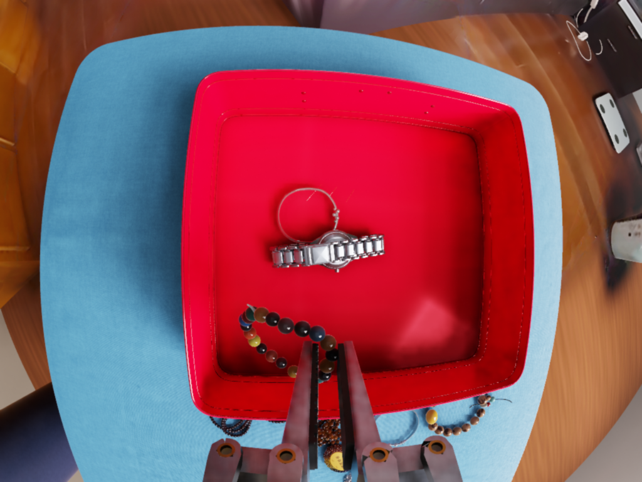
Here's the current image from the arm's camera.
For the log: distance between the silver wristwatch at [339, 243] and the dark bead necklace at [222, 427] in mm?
198mm
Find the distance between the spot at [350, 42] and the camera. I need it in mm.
249mm
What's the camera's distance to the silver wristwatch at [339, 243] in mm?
226mm
